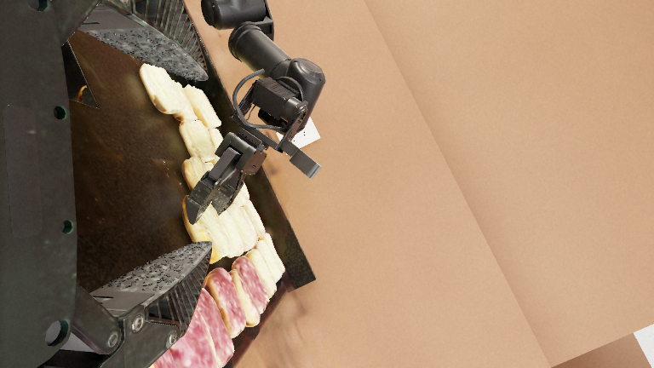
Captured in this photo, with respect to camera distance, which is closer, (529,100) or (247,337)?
(247,337)

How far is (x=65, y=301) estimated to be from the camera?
7.2 cm

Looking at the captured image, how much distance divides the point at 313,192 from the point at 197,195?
0.542 meters

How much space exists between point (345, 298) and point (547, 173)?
711mm

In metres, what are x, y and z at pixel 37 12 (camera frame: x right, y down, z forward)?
(-0.057, -0.034, 0.065)

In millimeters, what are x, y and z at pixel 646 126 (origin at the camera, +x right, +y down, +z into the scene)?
(925, -166, 955)

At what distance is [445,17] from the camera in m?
1.005

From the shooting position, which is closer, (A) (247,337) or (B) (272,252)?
(A) (247,337)

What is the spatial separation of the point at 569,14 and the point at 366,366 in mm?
1217

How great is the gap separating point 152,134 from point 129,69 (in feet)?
0.556

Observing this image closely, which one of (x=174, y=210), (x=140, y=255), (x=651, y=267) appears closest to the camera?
(x=140, y=255)

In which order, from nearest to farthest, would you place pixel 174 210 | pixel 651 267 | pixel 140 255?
pixel 140 255 → pixel 174 210 → pixel 651 267

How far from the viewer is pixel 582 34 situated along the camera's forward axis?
38.24 inches

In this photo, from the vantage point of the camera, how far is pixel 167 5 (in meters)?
0.132

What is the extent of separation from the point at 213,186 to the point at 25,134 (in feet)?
1.539

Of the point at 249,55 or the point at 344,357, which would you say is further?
the point at 344,357

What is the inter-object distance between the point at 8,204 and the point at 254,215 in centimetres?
92.3

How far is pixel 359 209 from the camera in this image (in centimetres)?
102.1

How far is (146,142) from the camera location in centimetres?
65.0

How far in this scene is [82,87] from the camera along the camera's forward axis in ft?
1.848

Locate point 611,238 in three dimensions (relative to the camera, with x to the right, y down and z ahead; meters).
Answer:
(0.829, 0.157, 0.960)

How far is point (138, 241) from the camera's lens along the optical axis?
500 mm

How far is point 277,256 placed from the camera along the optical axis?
99.4 centimetres
